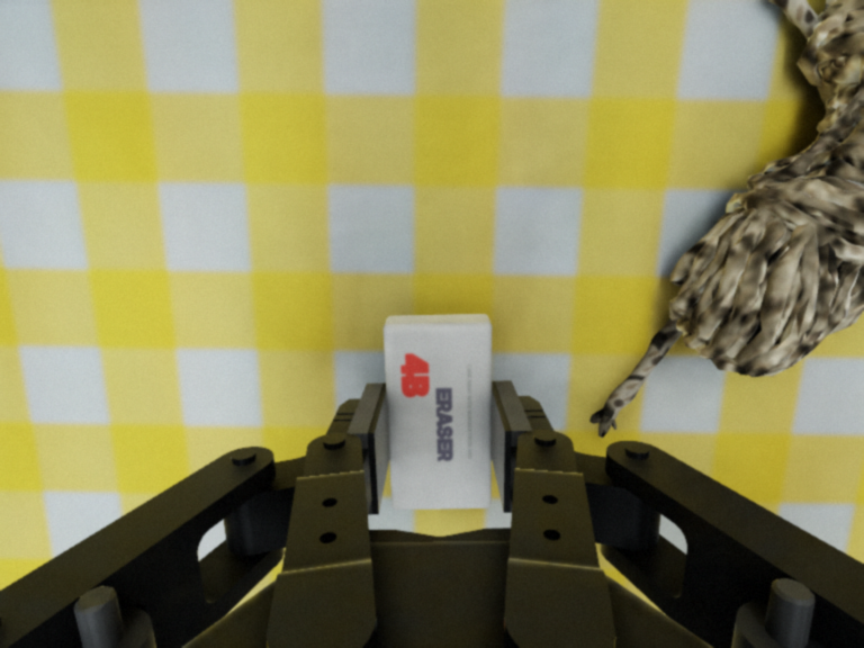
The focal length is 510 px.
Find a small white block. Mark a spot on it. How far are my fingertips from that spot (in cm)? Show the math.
Where the fingertips would meet: pixel (439, 419), depth ≈ 15.3 cm
Small white block: pixel (442, 396), depth ≈ 14.7 cm
Forward = object depth − fingertip depth = 14.7 − 15.3 = -0.6 cm
Right of the fingertips ≈ 0.1 cm
Down from the fingertips ≈ -0.8 cm
Distance = √(forward² + right² + down²) = √((-0.6)² + 0.1² + (-0.8)²) = 1.0 cm
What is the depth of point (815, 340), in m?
0.13
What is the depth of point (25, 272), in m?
0.17
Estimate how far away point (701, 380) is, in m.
0.18
